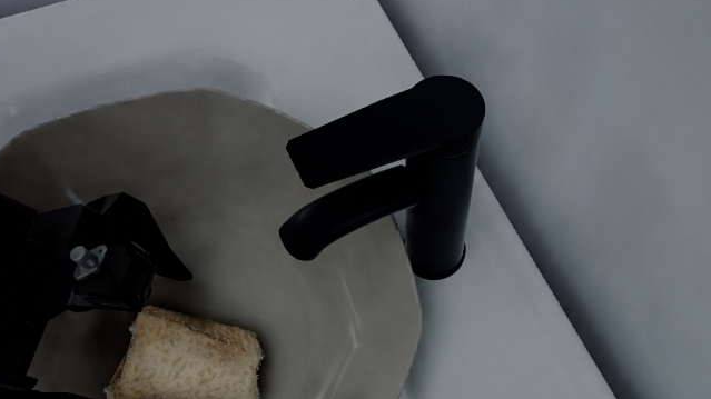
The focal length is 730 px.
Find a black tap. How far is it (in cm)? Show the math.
Position in the image: (343, 149)
Edges: (301, 181), (483, 98)
Span in the image = √((483 − 301)² + (181 − 98)²) = 200 px
Real span ≈ 10.5 cm
Distance from the camera = focal length × real span ÷ span in the image = 730 × 10.5 ÷ 200 = 38.3 cm
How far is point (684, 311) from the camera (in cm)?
42.1
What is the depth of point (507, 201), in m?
0.642
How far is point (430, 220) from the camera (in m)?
0.450
